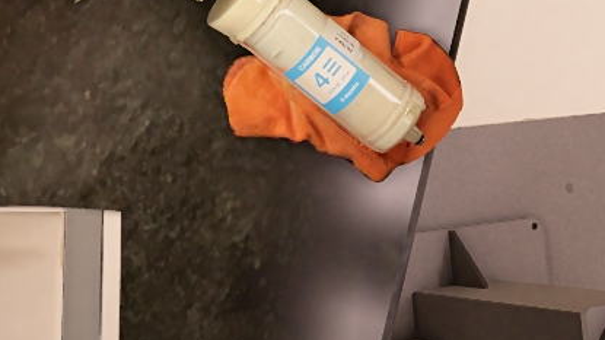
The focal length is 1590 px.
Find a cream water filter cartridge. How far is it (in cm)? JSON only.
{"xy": [280, 37], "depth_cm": 115.8}
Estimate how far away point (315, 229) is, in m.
1.216
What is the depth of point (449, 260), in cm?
191.6
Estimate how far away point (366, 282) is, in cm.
123.0
